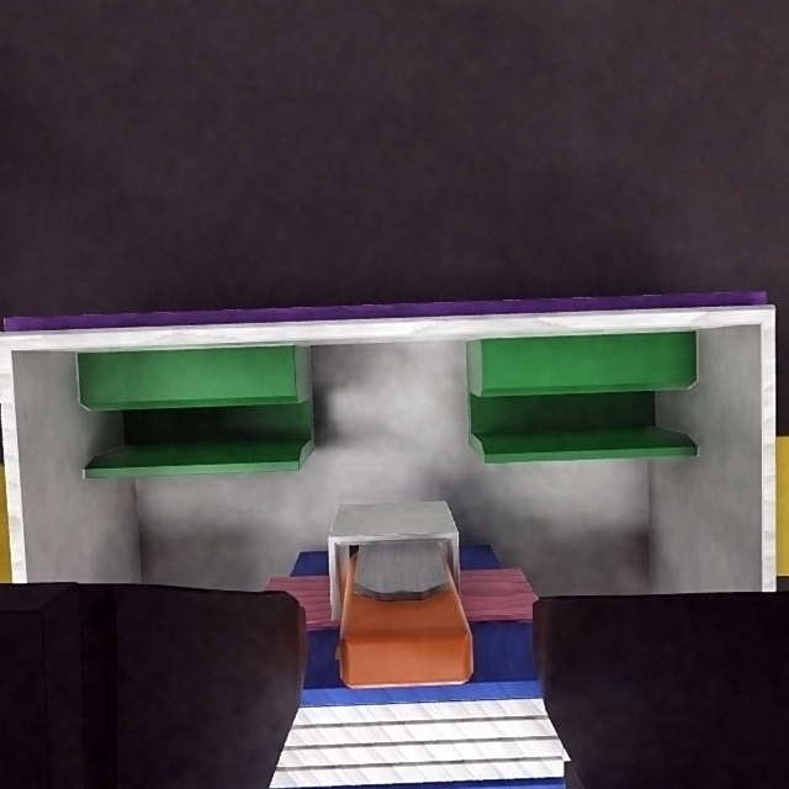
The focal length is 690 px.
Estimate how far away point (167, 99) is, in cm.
21.2
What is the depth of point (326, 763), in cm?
12.8
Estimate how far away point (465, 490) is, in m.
0.215
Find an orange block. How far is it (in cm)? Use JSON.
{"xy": [411, 596], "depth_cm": 12.4}
